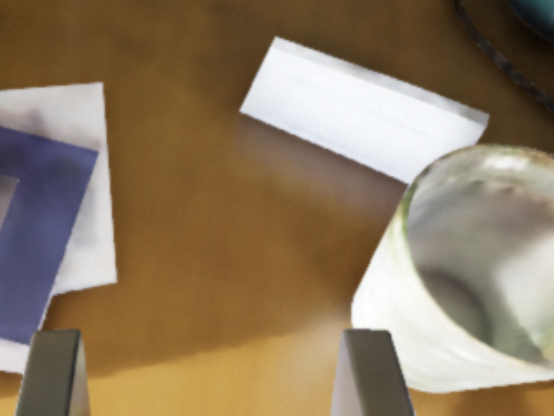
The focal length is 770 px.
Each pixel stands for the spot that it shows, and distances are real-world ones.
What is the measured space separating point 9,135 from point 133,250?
0.07m

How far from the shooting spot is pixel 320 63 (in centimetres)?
29.8

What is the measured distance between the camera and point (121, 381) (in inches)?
10.32

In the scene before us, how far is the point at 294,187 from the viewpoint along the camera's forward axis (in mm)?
312

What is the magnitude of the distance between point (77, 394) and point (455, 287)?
0.22 m

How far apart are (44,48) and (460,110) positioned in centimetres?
17.0

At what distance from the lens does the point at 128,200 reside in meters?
0.29

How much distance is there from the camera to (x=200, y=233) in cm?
29.3

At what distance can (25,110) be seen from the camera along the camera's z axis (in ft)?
0.97

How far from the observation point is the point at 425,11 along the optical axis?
374 mm

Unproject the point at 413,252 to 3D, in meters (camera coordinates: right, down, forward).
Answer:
(0.050, 0.016, 0.296)

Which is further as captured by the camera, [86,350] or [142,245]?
[142,245]

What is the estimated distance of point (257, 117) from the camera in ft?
1.06

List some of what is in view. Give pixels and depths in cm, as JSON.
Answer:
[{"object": "white wedge", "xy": [297, 86], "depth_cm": 30.7}]

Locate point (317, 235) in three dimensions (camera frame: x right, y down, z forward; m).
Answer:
(0.015, 0.010, 0.306)

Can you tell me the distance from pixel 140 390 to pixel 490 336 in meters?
0.13
